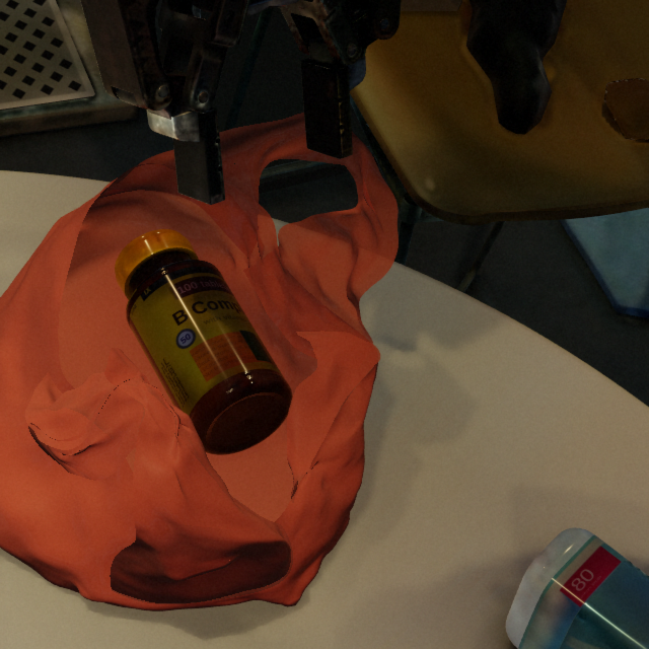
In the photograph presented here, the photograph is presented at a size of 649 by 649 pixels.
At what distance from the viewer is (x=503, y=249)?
8.131 ft

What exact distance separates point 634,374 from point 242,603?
166.3 cm

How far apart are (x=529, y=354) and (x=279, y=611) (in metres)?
0.203

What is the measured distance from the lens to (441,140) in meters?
1.486

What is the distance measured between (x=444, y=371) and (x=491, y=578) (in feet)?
0.394

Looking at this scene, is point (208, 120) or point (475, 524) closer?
point (208, 120)

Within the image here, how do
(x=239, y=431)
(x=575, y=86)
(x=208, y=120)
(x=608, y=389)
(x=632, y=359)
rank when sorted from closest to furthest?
(x=208, y=120)
(x=239, y=431)
(x=608, y=389)
(x=575, y=86)
(x=632, y=359)

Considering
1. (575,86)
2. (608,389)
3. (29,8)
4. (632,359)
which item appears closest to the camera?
(608,389)

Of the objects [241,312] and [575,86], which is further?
[575,86]

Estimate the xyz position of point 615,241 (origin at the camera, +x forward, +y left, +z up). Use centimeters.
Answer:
(249.7, -41.4, 11.8)

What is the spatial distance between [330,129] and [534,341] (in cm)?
23.1

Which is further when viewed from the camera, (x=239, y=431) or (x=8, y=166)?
(x=8, y=166)

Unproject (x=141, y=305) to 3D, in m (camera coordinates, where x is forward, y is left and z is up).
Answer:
(0.811, 0.085, 0.009)

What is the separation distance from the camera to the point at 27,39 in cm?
254.3

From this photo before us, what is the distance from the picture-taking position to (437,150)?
1471mm

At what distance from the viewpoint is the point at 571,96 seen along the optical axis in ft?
5.227

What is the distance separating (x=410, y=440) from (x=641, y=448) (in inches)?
4.48

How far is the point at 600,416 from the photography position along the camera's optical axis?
858mm

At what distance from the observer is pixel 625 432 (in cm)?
85.3

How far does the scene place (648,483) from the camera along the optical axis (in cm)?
83.4

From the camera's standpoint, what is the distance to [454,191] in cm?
143.3

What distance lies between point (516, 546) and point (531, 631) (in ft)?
0.215

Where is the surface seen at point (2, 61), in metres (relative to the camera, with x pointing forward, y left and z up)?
(2.505, 0.460, 0.376)
